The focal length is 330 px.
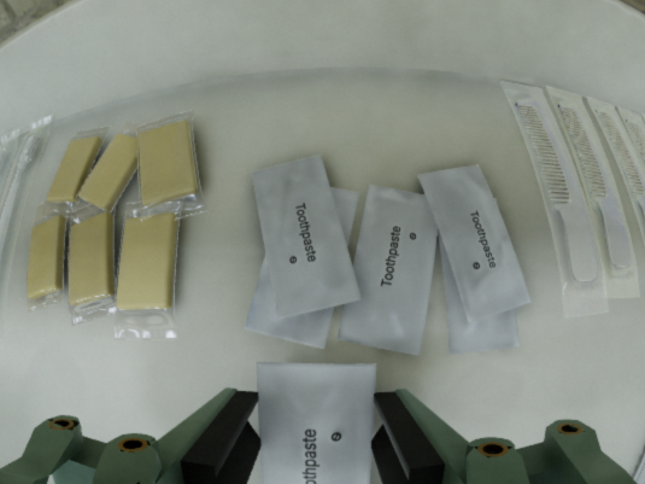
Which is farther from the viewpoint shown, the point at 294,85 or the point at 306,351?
the point at 294,85

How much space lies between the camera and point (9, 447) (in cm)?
12.2

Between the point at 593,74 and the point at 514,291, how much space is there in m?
0.21

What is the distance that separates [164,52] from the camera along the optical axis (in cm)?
18.5

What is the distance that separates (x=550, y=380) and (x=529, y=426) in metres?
0.03

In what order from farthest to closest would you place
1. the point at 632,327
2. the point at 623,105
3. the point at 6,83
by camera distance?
the point at 623,105
the point at 6,83
the point at 632,327

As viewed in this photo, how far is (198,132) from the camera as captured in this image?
19.7cm

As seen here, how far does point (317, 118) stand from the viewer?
0.19 m

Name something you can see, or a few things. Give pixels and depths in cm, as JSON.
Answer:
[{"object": "clear toothbrush packet", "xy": [27, 156], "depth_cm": 19.2}, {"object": "plastic packet", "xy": [112, 168], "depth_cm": 18.0}, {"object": "beige soap packet", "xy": [146, 264], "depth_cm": 15.5}, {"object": "white toothpaste packet", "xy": [310, 458], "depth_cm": 9.4}]

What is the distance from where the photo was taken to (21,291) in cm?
16.4

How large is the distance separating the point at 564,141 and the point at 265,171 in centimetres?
21.0

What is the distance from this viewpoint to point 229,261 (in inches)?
6.45

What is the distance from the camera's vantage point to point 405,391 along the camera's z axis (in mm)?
97

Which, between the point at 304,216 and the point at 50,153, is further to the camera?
the point at 50,153

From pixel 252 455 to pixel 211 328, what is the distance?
7.8 centimetres

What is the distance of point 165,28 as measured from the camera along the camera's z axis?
0.547 feet

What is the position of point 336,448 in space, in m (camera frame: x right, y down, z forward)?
(0.005, 0.070, 0.096)

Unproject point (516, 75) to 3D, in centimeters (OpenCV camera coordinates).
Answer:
(15.0, -13.1, 20.1)
